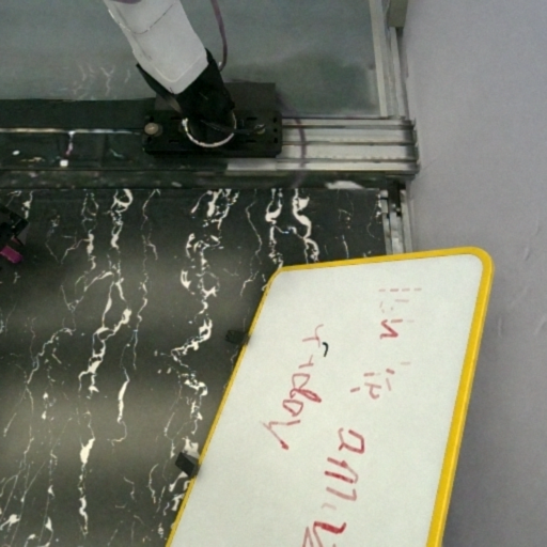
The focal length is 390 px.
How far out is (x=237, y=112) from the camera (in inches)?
22.80

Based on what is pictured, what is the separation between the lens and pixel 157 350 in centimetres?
49.6

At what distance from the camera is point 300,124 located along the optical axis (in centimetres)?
60.6

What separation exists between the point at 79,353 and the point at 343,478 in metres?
0.361

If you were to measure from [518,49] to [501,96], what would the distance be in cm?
4.1

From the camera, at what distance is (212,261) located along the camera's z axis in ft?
1.748

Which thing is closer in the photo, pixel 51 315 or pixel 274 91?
pixel 51 315

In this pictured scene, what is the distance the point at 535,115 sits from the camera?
1.114 feet

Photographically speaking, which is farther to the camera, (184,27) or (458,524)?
(458,524)

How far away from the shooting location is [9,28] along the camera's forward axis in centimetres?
65.4

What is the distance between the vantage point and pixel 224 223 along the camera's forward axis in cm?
55.0

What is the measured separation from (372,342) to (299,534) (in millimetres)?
157

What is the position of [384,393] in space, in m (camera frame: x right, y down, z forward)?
(0.084, 0.091, 0.300)

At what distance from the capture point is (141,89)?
0.619 meters

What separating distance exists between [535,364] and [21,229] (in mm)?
542

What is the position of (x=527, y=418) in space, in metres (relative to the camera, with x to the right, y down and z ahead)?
(0.222, 0.127, 0.345)

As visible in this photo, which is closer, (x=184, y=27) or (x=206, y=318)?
(x=184, y=27)

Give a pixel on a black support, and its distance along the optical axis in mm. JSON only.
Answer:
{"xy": [186, 459], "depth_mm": 437}
